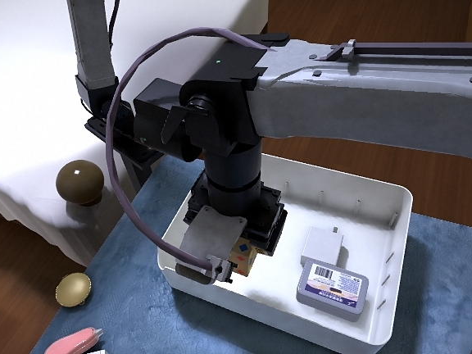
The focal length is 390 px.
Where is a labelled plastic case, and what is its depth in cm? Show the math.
Position in the image: (335, 292)
Endpoints: (325, 312), (340, 268)
Size in the image = √((340 - 325)² + (312 - 268)²) = 46 px
True size ≈ 6.6 cm
Distance = focal length × true size / size in the image = 390 × 6.6 / 46 = 56.0 cm
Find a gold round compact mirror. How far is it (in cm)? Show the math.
Position in the image: (68, 290)
Endpoints: (55, 290), (90, 290)
Size in the image = 90 - 55 = 35 px
True size ≈ 5.6 cm
Distance = focal length × true size / size in the image = 390 × 5.6 / 35 = 62.4 cm
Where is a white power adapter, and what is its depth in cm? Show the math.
Position in the image: (315, 245)
Endpoints: (304, 245), (340, 246)
Size in the image = √((340 - 304)² + (246 - 245)²) = 36 px
True size ≈ 5.5 cm
Distance = focal length × true size / size in the image = 390 × 5.5 / 36 = 59.6 cm
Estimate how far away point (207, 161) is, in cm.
36.7
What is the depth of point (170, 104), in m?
0.358
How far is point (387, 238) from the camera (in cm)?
62.7
